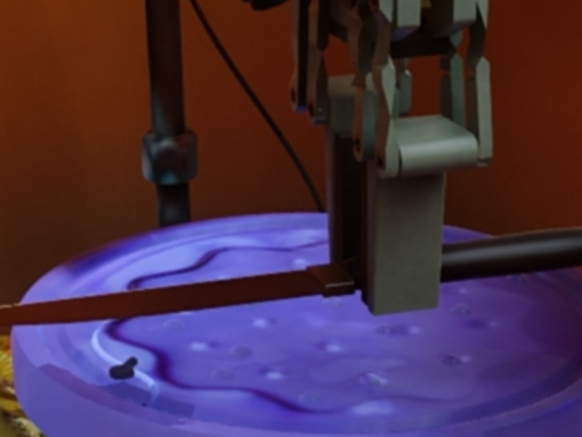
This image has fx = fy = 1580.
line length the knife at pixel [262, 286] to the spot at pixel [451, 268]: 6 centimeters
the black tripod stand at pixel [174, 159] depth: 78 centimeters
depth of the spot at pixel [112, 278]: 62 centimeters
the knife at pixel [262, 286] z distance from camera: 51 centimeters
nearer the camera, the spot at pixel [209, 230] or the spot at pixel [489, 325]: the spot at pixel [489, 325]
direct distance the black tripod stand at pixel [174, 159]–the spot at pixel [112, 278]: 17 centimeters
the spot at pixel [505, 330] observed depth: 58 centimeters
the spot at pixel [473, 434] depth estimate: 50 centimeters
